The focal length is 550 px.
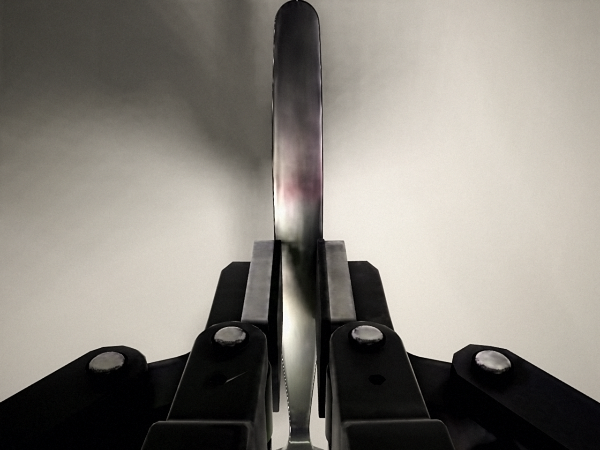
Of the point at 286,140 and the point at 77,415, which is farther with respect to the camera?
the point at 286,140

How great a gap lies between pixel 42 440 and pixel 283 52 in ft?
0.270

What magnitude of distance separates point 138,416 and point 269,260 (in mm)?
45

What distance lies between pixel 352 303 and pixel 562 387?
37 mm

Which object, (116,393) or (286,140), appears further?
(286,140)

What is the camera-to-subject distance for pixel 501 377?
79mm

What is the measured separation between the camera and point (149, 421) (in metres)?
0.082

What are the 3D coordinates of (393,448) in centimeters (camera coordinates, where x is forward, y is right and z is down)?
(6.1, 1.0, 2.5)

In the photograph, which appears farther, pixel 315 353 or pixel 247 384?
pixel 315 353

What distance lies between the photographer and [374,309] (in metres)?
0.106

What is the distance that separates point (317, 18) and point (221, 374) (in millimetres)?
73

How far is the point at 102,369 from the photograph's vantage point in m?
0.080

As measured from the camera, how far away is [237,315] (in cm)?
10.5

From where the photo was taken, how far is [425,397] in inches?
3.28

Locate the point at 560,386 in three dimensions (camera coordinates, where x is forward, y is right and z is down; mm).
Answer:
(78, 37, 23)

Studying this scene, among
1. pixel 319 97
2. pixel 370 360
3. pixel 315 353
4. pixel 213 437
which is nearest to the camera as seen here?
pixel 213 437

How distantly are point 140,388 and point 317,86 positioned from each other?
7.0 centimetres

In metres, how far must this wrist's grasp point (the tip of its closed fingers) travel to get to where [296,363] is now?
0.023

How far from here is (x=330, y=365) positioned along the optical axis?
88 mm

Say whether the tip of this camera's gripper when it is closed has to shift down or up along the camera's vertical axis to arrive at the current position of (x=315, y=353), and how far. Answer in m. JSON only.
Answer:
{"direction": "down", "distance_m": 0.019}

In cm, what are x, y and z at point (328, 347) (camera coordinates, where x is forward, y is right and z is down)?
(9.7, 0.5, 2.2)

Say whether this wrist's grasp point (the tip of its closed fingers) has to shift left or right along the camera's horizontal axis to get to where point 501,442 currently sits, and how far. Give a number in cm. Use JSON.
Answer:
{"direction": "right", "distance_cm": 3.0}

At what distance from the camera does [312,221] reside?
126 mm

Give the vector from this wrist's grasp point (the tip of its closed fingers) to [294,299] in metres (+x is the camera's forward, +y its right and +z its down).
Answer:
(0.000, -0.001, 0.005)

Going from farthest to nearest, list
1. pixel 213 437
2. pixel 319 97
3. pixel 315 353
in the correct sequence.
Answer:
pixel 315 353 → pixel 319 97 → pixel 213 437

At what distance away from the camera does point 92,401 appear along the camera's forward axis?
7.5cm
